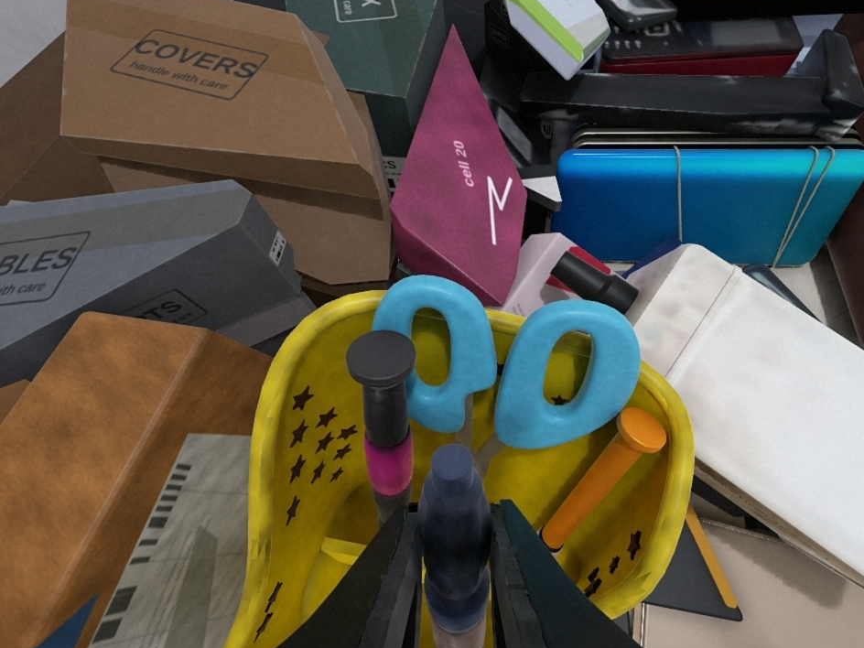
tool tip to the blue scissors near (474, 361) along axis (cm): 3
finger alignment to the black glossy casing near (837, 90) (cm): 20 to the right, then 12 up
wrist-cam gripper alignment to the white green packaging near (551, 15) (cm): 5 to the right, then 16 up
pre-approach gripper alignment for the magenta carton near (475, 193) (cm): 1 to the right, then 7 up
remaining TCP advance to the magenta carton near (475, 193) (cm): 15
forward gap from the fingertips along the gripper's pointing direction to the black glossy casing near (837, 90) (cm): 16
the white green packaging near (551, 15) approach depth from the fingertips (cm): 18
